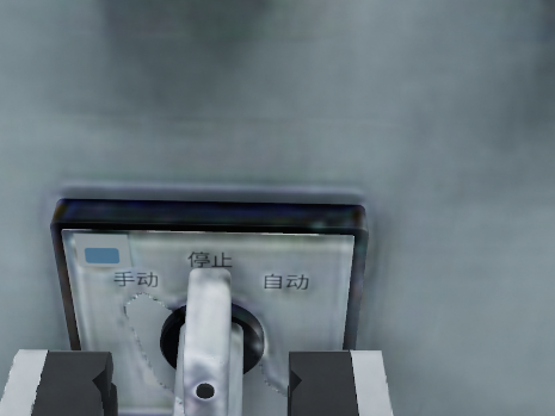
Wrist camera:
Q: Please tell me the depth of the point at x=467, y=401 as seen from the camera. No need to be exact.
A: 0.17 metres
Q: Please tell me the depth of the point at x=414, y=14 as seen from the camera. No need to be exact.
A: 0.12 metres
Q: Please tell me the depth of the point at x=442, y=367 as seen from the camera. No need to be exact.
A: 0.16 metres
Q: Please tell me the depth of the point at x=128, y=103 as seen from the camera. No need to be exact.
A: 0.13 metres
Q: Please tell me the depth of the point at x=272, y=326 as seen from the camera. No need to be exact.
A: 0.15 metres
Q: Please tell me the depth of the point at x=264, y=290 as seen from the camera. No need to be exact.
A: 0.14 metres
